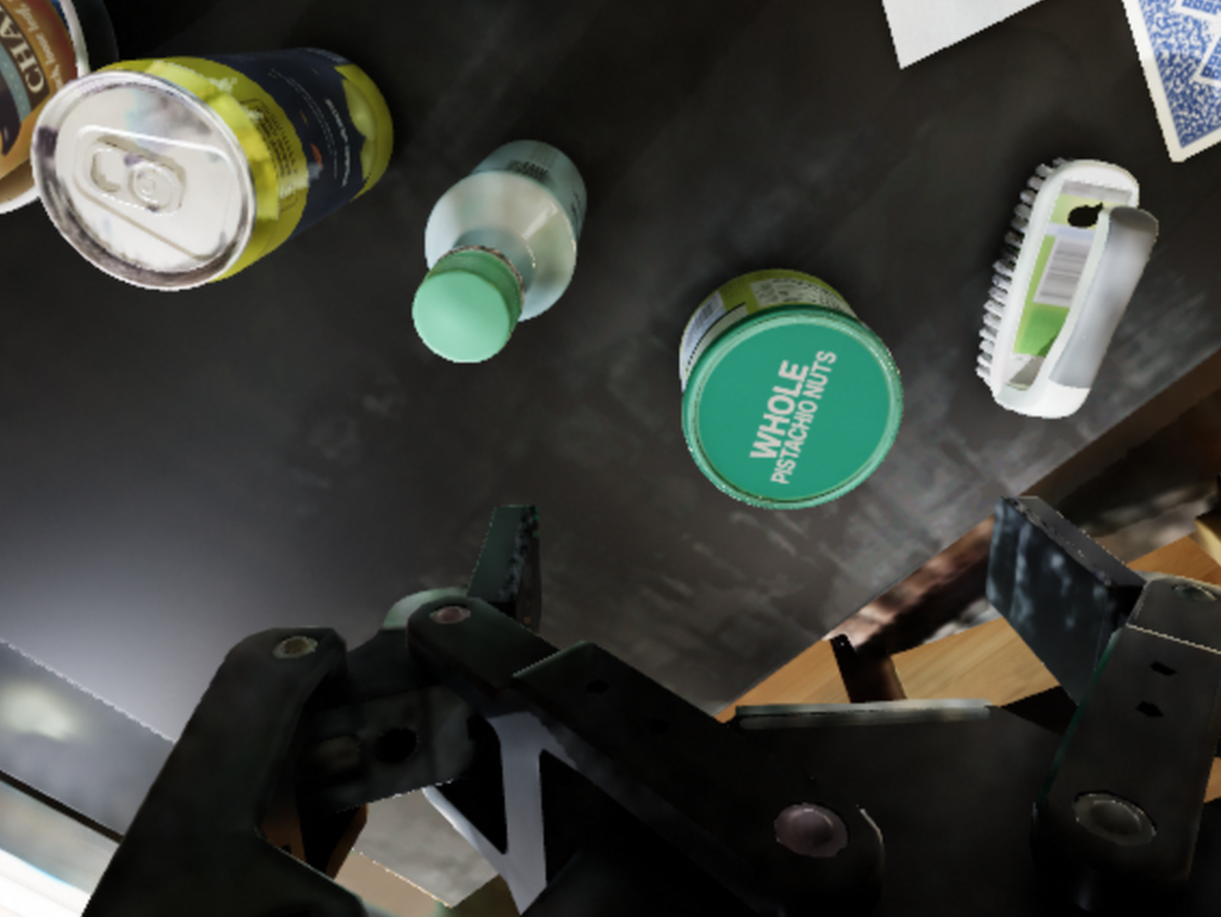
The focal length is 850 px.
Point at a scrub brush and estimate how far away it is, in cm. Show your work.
Pixel: (1064, 242)
Edges: (1011, 409), (1109, 164)
Span in pixels = sqrt((1109 - 1011)^2 + (409 - 164)^2) = 264 px
Physical span ≈ 10.3 cm
Depth = focal length * physical span / span in pixels = 850 * 10.3 / 264 = 33.2 cm
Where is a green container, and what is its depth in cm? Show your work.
Pixel: (833, 398)
Edges: (682, 406), (903, 406)
Span in pixels = 903 - 682 = 221 px
Physical span ≈ 8.7 cm
Depth = focal length * physical span / span in pixels = 850 * 8.7 / 221 = 33.5 cm
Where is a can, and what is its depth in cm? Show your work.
Pixel: (234, 154)
Edges: (205, 56), (221, 277)
Span in pixels = sqrt((221 - 205)^2 + (277 - 56)^2) = 222 px
Physical span ≈ 6.2 cm
Depth = focal length * physical span / span in pixels = 850 * 6.2 / 222 = 23.7 cm
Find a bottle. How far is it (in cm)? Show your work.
Pixel: (533, 229)
Edges: (453, 184), (575, 256)
Span in pixels = sqrt((575 - 453)^2 + (256 - 184)^2) = 142 px
Physical span ≈ 4.3 cm
Depth = focal length * physical span / span in pixels = 850 * 4.3 / 142 = 25.7 cm
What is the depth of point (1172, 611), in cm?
11.0
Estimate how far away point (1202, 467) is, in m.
0.758
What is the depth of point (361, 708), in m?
0.103
